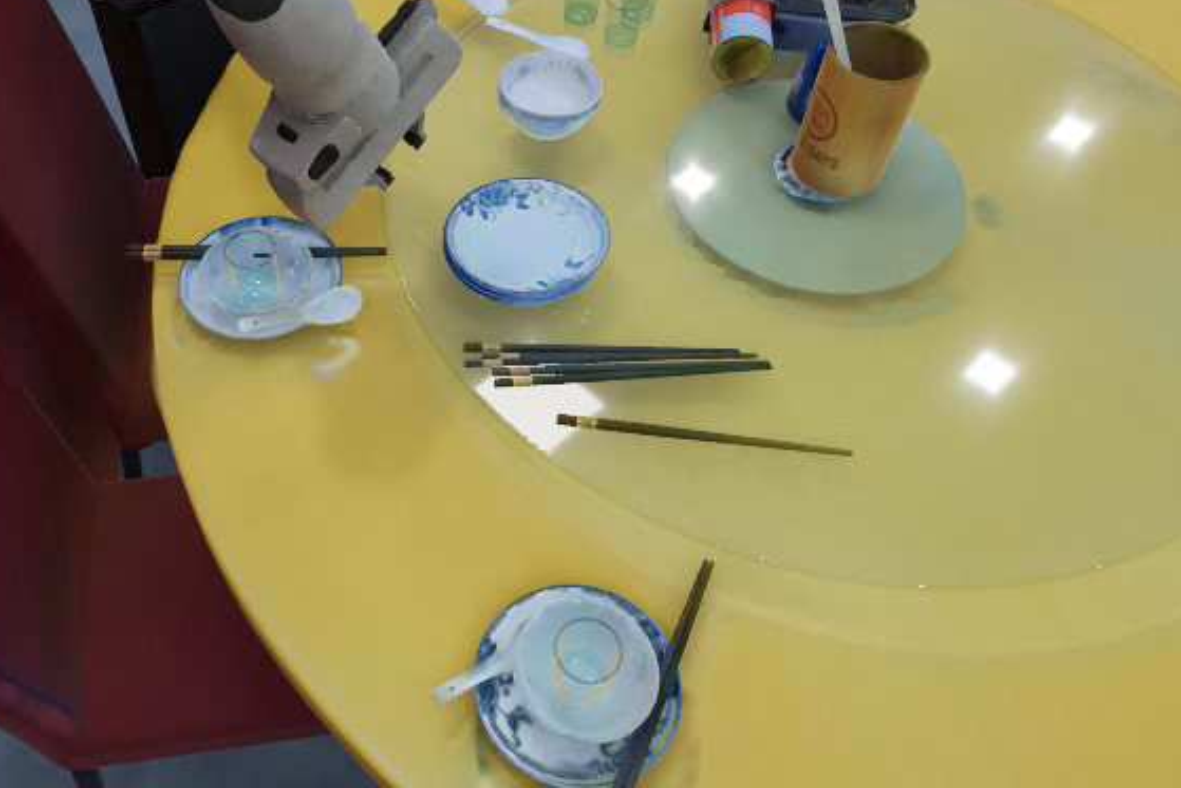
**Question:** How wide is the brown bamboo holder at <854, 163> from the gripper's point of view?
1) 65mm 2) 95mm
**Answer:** 2) 95mm

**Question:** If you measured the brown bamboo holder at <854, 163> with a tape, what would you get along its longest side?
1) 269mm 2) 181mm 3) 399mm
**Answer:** 2) 181mm

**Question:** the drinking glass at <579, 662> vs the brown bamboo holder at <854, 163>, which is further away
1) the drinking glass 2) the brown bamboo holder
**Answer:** 2) the brown bamboo holder

